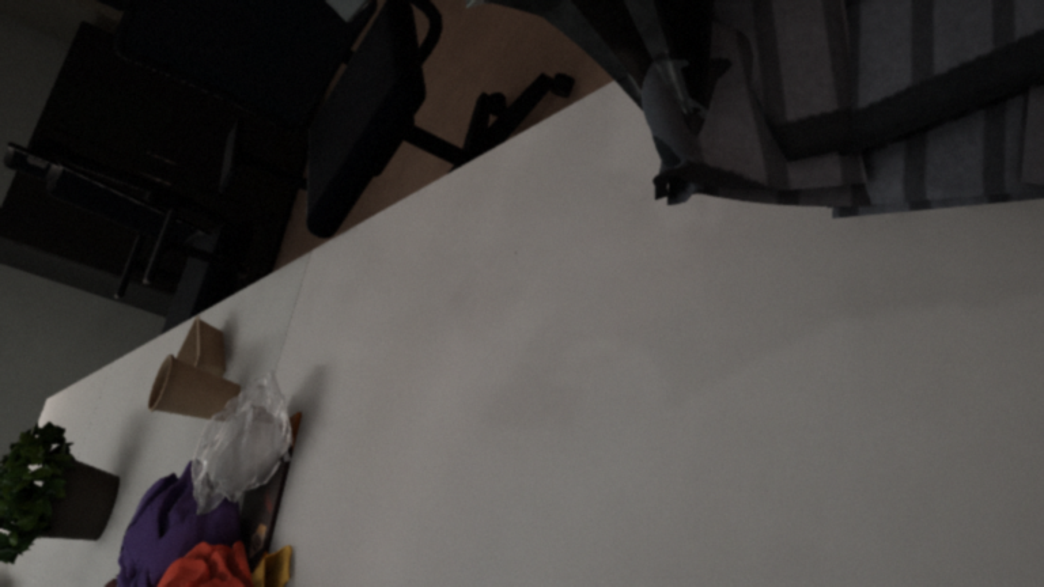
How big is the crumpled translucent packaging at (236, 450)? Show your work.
Real span ≈ 11.6 cm
Edges: (194, 488), (286, 407)
Apparent span = √((286 - 194)² + (488 - 407)²) = 123 px
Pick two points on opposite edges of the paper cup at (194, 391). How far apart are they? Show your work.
Real span ≈ 6.1 cm
Edges: (184, 415), (203, 371)
Apparent span = √((203 - 184)² + (415 - 371)²) = 48 px
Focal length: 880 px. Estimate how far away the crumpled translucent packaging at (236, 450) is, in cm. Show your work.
Depth = focal length · real span / apparent span = 880 · 11.6 / 123 = 83.0 cm
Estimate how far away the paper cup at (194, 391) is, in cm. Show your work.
Depth = focal length · real span / apparent span = 880 · 6.1 / 48 = 111.8 cm
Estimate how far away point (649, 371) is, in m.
0.494
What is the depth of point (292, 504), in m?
0.873
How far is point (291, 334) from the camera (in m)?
1.073
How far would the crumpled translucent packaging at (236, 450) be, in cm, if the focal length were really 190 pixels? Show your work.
Depth = focal length · real span / apparent span = 190 · 11.6 / 123 = 17.9 cm
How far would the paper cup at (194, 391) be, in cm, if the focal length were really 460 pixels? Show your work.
Depth = focal length · real span / apparent span = 460 · 6.1 / 48 = 58.5 cm
